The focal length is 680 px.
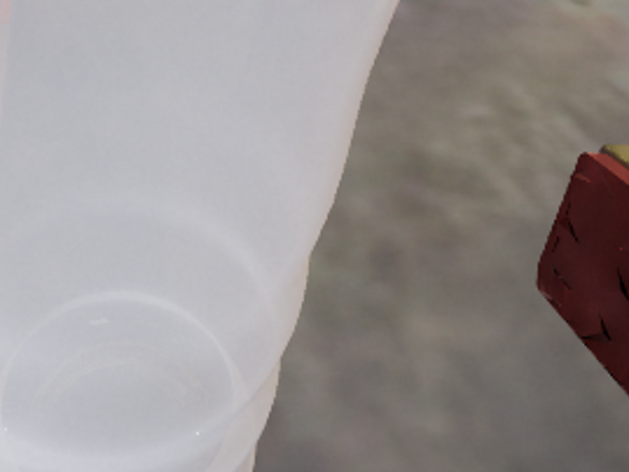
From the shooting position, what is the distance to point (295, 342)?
0.177 m

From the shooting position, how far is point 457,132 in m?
0.240

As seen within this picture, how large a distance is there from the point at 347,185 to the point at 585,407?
0.081 metres

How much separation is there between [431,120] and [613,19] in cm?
11.1

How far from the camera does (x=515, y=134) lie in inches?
9.63

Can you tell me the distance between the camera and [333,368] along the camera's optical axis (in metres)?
0.175

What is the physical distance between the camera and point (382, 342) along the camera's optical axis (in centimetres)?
18.3

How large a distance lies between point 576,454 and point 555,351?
2.6 centimetres

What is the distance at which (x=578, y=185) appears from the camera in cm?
7.6

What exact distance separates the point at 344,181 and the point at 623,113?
108mm

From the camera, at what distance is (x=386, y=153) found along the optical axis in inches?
8.95

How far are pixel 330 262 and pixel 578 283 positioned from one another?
12.0 cm

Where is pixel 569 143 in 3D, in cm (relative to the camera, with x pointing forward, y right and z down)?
(24.6, 7.9, -3.2)

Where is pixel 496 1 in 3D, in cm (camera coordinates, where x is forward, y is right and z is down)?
(29.8, 7.2, -9.9)

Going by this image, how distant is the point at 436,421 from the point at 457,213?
0.219 feet

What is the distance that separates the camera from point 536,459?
0.173 m

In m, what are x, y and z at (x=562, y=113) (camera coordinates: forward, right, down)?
(0.256, 0.081, -0.044)

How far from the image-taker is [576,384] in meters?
0.188
